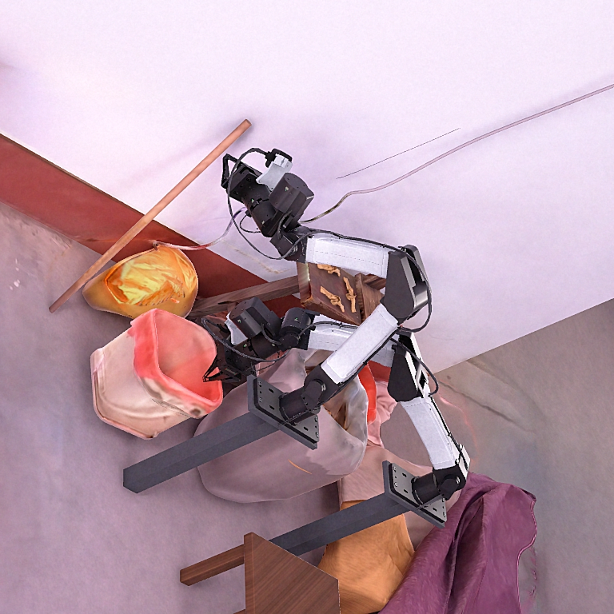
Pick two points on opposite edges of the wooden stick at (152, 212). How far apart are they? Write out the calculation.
Actual size ≈ 60.5 cm
Opposite edges: (49, 311), (249, 121)
Size in the image = √((249 - 49)² + (311 - 121)²) = 276 px
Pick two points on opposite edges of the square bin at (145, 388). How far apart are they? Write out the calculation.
Actual size ≈ 24.1 cm
Opposite edges: (131, 321), (175, 425)
Size in the image = √((175 - 131)² + (425 - 321)²) = 113 px
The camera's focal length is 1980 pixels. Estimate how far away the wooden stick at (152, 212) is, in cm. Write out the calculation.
Depth = focal length · actual size / size in the image = 1980 · 60.5 / 276 = 434.0 cm
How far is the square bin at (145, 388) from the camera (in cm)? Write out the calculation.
Depth = focal length · actual size / size in the image = 1980 · 24.1 / 113 = 422.3 cm
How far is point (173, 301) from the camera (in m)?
4.350
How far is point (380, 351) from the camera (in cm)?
406.2
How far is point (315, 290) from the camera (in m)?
4.300
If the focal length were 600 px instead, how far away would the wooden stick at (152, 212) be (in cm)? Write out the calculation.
Depth = focal length · actual size / size in the image = 600 · 60.5 / 276 = 131.5 cm
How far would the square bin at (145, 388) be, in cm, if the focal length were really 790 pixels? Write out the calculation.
Depth = focal length · actual size / size in the image = 790 · 24.1 / 113 = 168.5 cm
